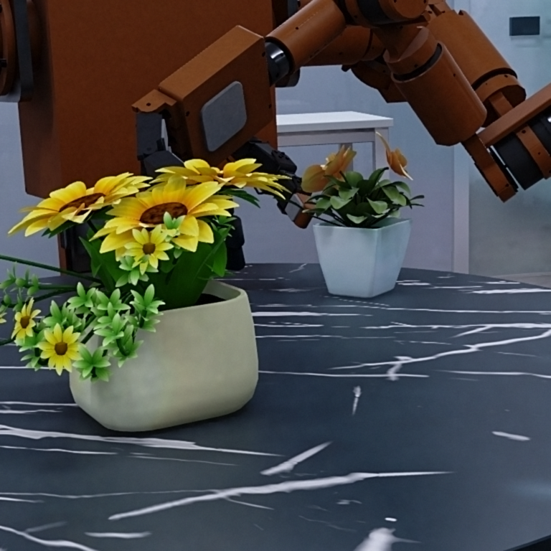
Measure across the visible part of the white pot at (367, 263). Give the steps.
Actual size ≈ 10.4 cm
Opposite edges: (317, 247), (410, 191)
Apparent size = √((410 − 317)² + (247 − 191)²) = 109 px
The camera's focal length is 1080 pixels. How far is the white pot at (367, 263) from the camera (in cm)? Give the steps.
Distance = focal length × actual size ÷ apparent size = 1080 × 10.4 ÷ 109 = 103.0 cm
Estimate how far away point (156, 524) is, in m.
0.543
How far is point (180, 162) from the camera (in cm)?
102.4
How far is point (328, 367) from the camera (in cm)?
80.6
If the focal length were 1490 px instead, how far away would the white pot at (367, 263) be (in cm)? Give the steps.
Distance = focal length × actual size ÷ apparent size = 1490 × 10.4 ÷ 109 = 142.2 cm
